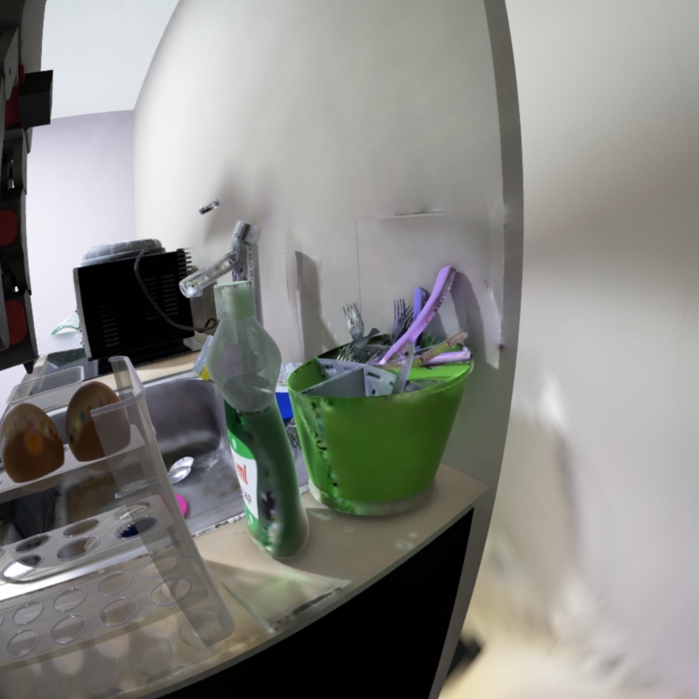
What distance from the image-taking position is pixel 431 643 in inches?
18.15

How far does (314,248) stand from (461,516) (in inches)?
17.11

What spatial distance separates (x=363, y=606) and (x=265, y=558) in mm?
109

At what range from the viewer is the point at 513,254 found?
1.018ft

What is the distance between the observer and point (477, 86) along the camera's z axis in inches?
11.24

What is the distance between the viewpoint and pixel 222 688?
0.694 feet

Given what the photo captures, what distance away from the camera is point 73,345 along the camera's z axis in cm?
89.4

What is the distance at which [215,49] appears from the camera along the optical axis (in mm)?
757

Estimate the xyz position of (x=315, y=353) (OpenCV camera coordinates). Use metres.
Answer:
(-0.058, 0.007, 0.627)

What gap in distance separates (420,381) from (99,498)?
2.246 ft

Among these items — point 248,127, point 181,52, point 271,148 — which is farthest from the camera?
point 181,52

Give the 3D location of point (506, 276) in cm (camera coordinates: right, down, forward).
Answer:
(14.7, -7.0, 32.2)

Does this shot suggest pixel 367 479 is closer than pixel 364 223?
Yes

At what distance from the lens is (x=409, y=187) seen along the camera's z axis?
0.39m

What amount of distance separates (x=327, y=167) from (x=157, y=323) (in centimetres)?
69.1

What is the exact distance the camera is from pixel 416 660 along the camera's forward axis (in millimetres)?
450

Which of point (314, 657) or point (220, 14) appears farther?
point (220, 14)

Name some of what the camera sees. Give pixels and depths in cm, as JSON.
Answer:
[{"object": "green utensil holder", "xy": [386, 464], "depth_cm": 32.3}, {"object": "brown egg", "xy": [23, 438], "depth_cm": 14.1}, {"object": "green dish soap bottle", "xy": [263, 483], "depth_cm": 27.4}, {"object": "clear egg tray", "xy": [192, 590], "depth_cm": 19.8}, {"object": "lilac utensil", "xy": [446, 282], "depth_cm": 35.4}, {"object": "chrome tap", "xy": [244, 257], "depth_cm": 56.7}]
